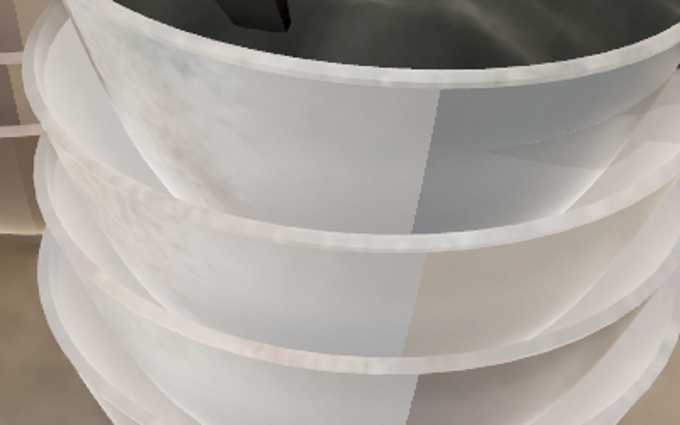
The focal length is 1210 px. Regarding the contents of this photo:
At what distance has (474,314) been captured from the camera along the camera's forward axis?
0.631ft

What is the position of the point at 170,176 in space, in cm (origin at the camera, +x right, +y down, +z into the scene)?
(-2.9, -0.6, 20.3)

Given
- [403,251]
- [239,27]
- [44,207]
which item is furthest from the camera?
[44,207]

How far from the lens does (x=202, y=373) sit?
0.200 metres

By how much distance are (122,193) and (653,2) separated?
92 mm

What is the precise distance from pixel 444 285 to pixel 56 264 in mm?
94

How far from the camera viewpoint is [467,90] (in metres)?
0.166

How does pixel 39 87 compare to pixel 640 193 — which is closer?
pixel 640 193

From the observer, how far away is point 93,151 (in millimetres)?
227

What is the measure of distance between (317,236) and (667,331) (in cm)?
8.6

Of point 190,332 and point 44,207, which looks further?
point 44,207

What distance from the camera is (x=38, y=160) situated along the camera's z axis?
0.745ft

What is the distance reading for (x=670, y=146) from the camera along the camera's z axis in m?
0.216

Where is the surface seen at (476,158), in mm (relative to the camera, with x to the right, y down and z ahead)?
(20, -8, 178)

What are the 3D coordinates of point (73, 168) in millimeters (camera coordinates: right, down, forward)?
(-43, -7, 196)

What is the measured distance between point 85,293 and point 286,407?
0.070 m

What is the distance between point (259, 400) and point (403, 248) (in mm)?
43

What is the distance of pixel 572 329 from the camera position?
0.194 meters

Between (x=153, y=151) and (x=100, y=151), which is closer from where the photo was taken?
(x=153, y=151)

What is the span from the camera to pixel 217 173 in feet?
0.620

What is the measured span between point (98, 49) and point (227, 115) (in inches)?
1.07

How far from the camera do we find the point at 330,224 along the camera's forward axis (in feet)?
0.624

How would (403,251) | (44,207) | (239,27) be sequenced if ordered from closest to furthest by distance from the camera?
(403,251) < (239,27) < (44,207)
